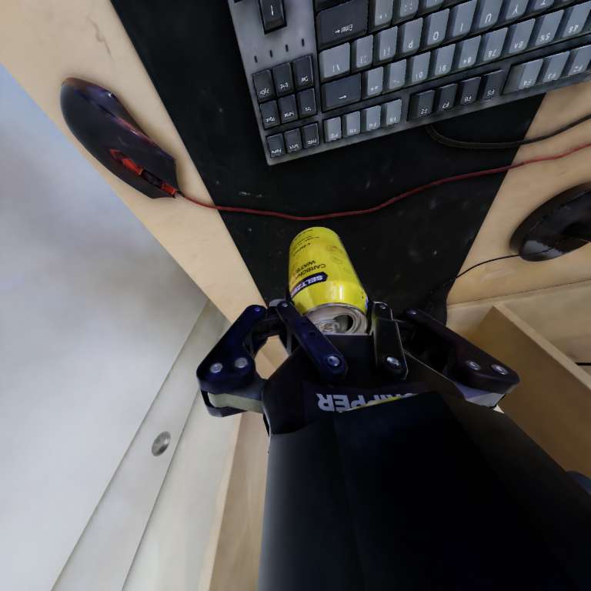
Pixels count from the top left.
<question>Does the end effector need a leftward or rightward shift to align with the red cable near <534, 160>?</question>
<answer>right</answer>
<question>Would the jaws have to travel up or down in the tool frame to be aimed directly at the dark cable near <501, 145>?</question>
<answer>up</answer>
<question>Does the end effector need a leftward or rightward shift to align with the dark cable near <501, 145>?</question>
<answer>right</answer>
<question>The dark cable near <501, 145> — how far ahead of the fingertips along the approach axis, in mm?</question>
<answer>approximately 107 mm</answer>
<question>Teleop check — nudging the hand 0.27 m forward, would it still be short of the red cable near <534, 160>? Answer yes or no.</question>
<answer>no</answer>
